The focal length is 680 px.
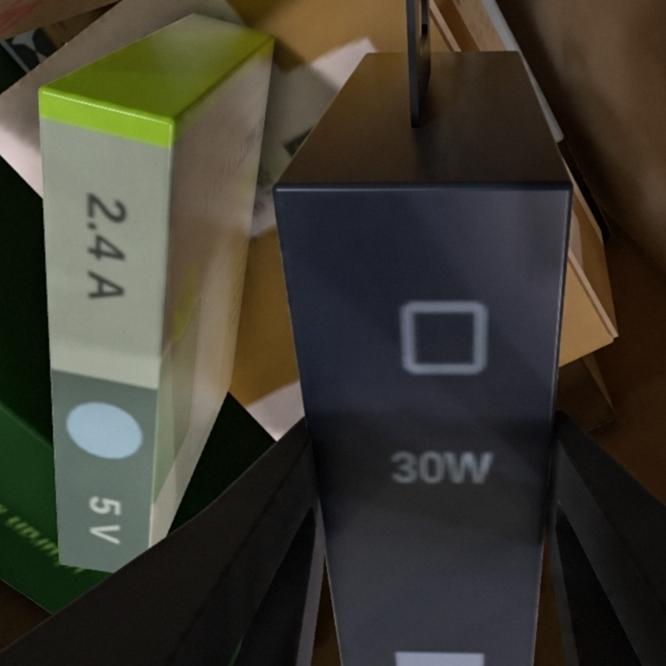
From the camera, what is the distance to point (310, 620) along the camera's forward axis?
0.336ft

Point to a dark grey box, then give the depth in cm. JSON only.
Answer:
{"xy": [459, 355], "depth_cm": 9.0}

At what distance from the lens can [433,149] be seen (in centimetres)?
9.0

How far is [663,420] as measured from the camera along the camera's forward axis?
0.242m

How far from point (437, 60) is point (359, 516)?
9.6cm

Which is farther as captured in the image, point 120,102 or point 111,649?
point 120,102

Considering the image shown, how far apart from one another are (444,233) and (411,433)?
0.104 feet

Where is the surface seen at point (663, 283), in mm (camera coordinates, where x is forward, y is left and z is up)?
(301, -156, 23)

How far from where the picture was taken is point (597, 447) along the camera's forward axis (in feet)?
0.294

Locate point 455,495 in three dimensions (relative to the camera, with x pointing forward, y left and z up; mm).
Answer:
(104, -19, -25)

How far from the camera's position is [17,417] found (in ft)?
0.670

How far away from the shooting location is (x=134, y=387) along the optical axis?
5.33 inches

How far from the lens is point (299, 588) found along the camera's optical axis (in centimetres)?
10.0

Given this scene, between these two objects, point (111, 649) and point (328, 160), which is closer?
point (111, 649)

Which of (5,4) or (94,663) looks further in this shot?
(5,4)

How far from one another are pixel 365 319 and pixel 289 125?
0.104 m

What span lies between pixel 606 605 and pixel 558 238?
52mm

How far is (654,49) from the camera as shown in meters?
0.171
